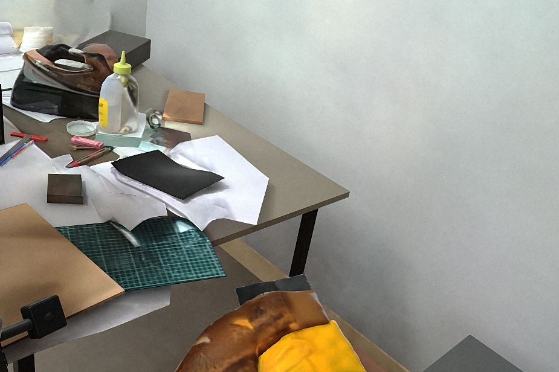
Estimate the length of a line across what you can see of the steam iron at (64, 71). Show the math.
Real span ~ 19.0 cm
Edges: (53, 115), (71, 47)
Span in the image = sqrt((71 - 53)**2 + (115 - 47)**2) = 70 px
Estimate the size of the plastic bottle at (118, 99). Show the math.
Real span ~ 15.5 cm
Edges: (118, 132), (119, 74)
Span in the image = sqrt((119 - 118)**2 + (132 - 74)**2) = 58 px
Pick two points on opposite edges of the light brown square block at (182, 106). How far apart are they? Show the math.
Real span ~ 11.5 cm
Edges: (165, 104), (203, 109)
Span in the image = sqrt((203 - 165)**2 + (109 - 104)**2) = 38 px
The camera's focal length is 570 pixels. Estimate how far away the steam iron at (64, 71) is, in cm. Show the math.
Depth = focal length * real span / span in the image = 570 * 19.0 / 70 = 154.7 cm
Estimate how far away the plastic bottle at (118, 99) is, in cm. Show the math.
Depth = focal length * real span / span in the image = 570 * 15.5 / 58 = 152.3 cm
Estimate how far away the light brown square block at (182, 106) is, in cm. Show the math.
Depth = focal length * real span / span in the image = 570 * 11.5 / 38 = 172.5 cm
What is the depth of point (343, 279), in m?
1.956
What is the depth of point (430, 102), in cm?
156.1
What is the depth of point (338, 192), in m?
1.486
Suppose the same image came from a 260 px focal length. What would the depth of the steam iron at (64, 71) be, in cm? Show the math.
Depth = focal length * real span / span in the image = 260 * 19.0 / 70 = 70.6 cm
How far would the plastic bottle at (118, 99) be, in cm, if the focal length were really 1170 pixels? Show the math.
Depth = focal length * real span / span in the image = 1170 * 15.5 / 58 = 312.7 cm
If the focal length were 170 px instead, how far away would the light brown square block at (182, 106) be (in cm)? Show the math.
Depth = focal length * real span / span in the image = 170 * 11.5 / 38 = 51.4 cm
